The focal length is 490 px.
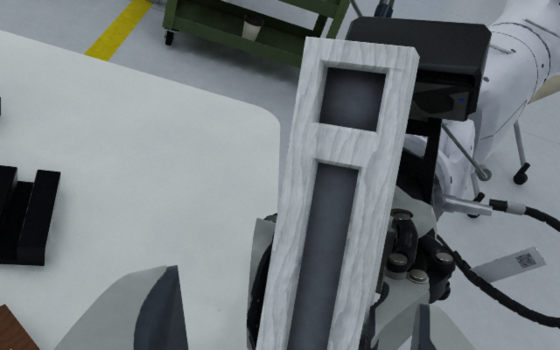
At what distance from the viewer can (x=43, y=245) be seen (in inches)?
16.49

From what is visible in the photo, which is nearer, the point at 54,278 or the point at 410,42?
the point at 410,42

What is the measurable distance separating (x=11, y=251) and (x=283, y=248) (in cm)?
32.6

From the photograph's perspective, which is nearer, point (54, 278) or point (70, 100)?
point (54, 278)

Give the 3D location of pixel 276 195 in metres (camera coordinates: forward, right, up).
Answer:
(0.611, -0.004, -0.025)

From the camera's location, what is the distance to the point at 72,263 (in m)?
0.443

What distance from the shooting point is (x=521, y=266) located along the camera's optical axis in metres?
0.275

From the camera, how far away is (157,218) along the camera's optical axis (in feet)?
1.700

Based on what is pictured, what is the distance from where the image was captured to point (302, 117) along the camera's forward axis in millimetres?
195

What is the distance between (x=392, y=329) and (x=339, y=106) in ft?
0.302

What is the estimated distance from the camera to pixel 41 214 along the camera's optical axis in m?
0.443

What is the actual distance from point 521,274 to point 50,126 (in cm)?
162.6

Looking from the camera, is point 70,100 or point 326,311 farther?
point 70,100

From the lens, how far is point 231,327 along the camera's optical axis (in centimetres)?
44.5

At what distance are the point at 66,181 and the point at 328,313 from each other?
0.403m

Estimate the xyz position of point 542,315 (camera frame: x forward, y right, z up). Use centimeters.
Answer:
(28.7, 15.3, -8.2)

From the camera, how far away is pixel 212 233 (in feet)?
1.728

